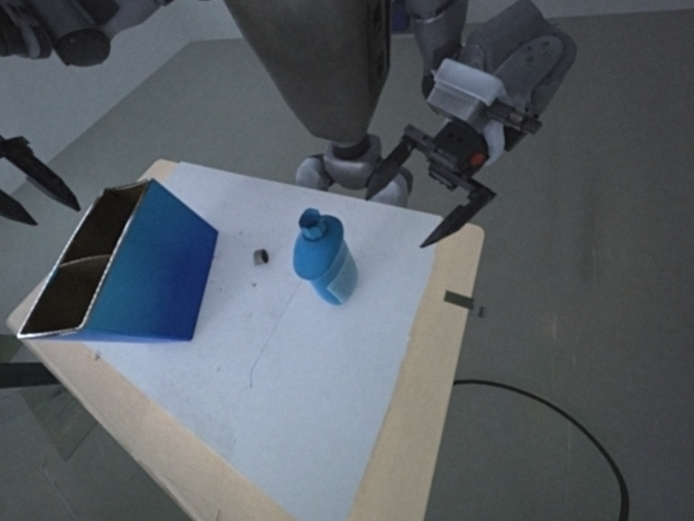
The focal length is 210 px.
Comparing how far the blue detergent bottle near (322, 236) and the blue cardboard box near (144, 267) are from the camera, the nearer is the blue detergent bottle.
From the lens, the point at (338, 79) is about 0.305 metres away.
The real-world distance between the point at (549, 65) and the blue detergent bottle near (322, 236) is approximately 0.246 metres.
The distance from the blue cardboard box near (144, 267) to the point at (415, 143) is 0.433 metres.
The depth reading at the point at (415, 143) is 0.229 metres.
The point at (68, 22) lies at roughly 0.251 metres from the camera.
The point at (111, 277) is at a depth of 0.292 metres.
